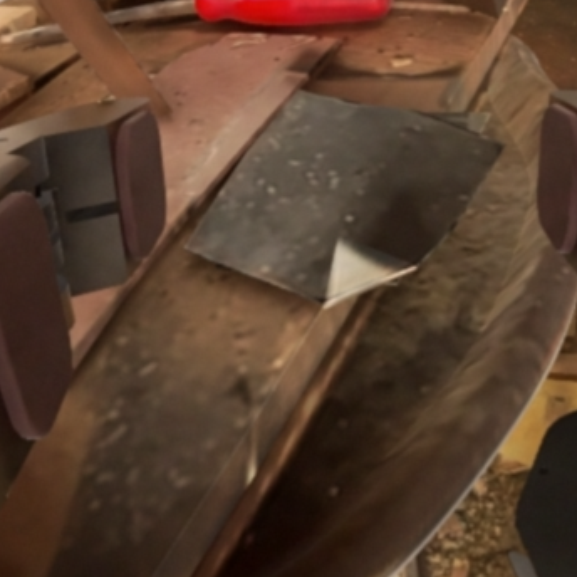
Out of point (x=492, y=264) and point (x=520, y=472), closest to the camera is point (x=492, y=264).
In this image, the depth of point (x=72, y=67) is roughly 30.0 centimeters.
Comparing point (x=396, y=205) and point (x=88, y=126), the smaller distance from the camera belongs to point (x=88, y=126).
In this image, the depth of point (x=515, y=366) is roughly 16.2 centimeters.
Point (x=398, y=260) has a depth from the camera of 15.4 centimeters.
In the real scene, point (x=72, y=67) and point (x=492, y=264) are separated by 23.8 centimeters, point to point.
